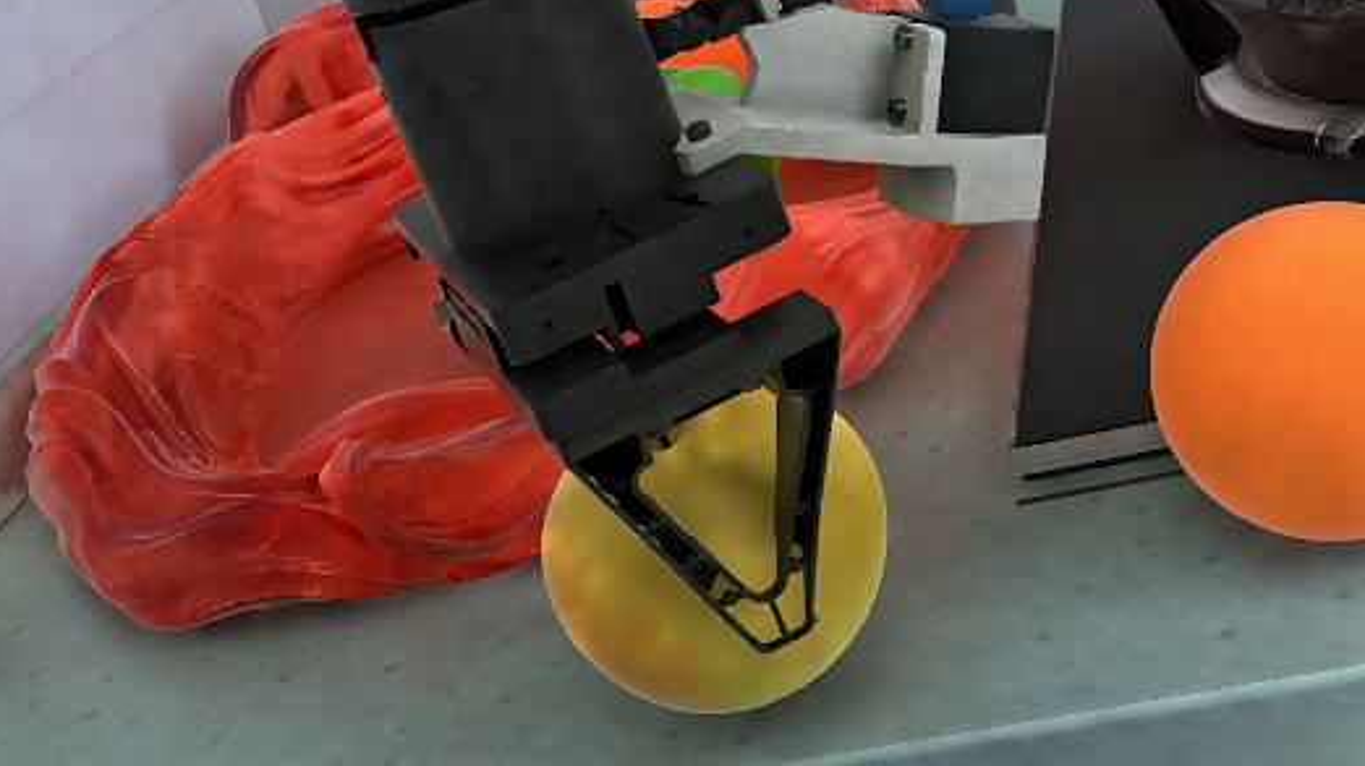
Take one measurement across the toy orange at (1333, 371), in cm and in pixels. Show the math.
Actual span ~ 7.5 cm
Edges: (1333, 201), (1333, 540)
Apparent span = 540 - 201 = 339 px
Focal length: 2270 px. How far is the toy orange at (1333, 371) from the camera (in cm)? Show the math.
Depth = focal length * actual span / apparent span = 2270 * 7.5 / 339 = 50.2 cm
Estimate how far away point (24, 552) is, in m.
0.775
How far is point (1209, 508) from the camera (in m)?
0.550
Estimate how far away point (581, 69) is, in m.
0.462
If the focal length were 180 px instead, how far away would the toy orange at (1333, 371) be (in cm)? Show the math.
Depth = focal length * actual span / apparent span = 180 * 7.5 / 339 = 4.0 cm
